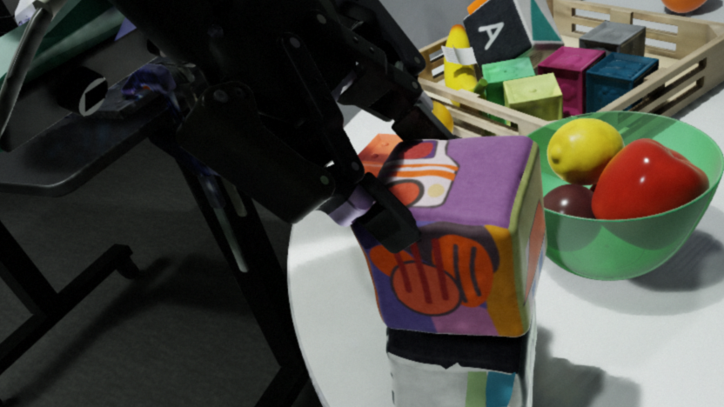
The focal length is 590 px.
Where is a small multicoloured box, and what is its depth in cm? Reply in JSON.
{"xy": [482, 258], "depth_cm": 25.9}
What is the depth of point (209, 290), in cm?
177.1
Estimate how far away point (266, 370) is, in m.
1.47
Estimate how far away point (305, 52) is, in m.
0.25
